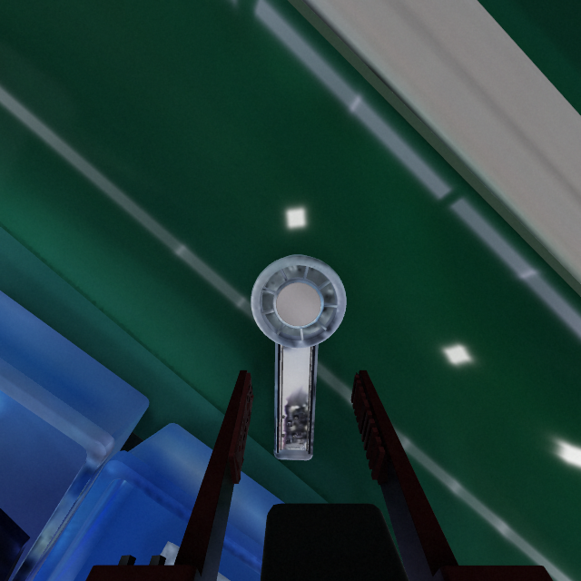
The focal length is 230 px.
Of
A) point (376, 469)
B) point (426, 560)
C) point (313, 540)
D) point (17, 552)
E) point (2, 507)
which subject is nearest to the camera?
point (313, 540)

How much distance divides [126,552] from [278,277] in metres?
0.29

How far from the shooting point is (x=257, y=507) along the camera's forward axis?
0.18 meters

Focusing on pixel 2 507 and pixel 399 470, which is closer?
pixel 399 470

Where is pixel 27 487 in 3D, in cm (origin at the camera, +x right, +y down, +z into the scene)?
(-22.7, 17.0, 20.1)

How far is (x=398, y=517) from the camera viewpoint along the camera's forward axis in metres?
0.08

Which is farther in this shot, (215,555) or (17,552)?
(17,552)

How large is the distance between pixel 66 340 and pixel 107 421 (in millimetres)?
84

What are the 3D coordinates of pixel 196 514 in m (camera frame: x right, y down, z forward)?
(-0.030, 0.071, 0.074)

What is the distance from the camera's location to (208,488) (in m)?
0.08

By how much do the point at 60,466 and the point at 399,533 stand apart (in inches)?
10.67

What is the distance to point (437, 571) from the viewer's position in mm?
61

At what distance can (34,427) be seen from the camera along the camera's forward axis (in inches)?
7.71

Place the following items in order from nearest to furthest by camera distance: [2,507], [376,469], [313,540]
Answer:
[313,540], [376,469], [2,507]

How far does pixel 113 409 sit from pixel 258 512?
133mm

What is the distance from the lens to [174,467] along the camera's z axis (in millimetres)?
162

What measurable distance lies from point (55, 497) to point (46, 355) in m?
0.14

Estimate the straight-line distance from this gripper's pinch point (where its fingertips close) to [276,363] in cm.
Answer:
3.2

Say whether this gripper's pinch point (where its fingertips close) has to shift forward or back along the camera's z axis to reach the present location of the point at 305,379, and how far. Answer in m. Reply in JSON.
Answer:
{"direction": "forward", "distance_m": 0.032}

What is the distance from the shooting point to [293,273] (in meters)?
0.14

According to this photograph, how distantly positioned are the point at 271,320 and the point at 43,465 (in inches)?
9.69

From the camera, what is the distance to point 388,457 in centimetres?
9.1

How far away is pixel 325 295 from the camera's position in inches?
5.44

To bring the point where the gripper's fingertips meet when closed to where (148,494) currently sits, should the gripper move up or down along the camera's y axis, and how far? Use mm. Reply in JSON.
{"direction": "down", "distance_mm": 68}

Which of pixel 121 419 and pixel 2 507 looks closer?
pixel 121 419

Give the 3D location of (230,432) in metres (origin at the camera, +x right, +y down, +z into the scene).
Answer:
(-0.025, 0.059, 0.097)

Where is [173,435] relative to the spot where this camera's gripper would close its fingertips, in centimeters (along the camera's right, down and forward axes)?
(-10.0, 6.1, 5.3)
